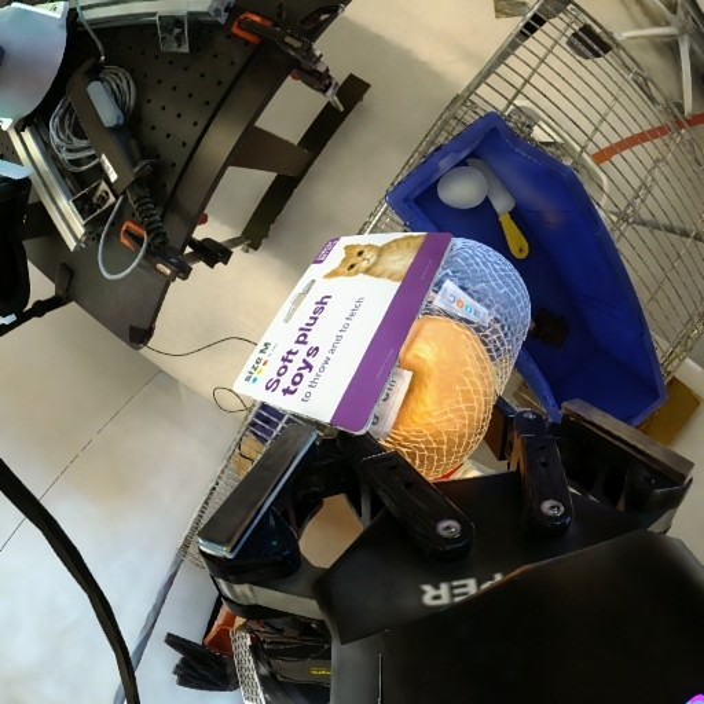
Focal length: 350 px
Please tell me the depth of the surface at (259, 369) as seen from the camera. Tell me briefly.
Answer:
Approximately 152 mm.
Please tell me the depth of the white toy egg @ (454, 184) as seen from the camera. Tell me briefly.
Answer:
Approximately 302 mm.
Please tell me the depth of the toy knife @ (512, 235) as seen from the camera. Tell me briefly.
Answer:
Approximately 345 mm.
